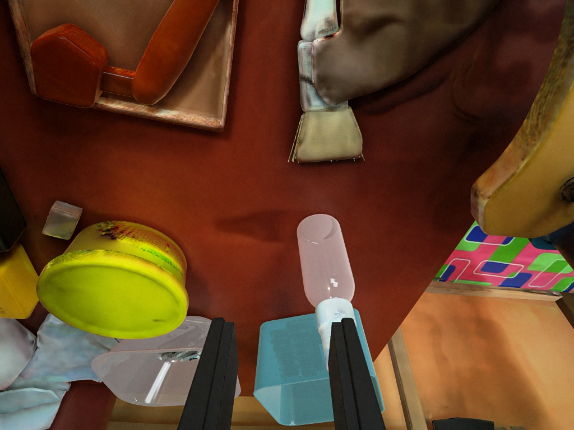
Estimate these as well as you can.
nearer item, pixel (566, 384) vs the translucent pink bottle seen at (317, 261):
translucent pink bottle seen at (317, 261)
pixel (44, 194) compared to pixel (151, 332), nearer:
pixel (44, 194)
3D distance between pixel (44, 194) and the translucent pink bottle seen at (317, 261) (mm):
178
lens-to-small grey block seen at (62, 219) distance (mm):
230
pixel (244, 249) range from camera (mm):
268
pixel (415, 421) depth (mm):
1221
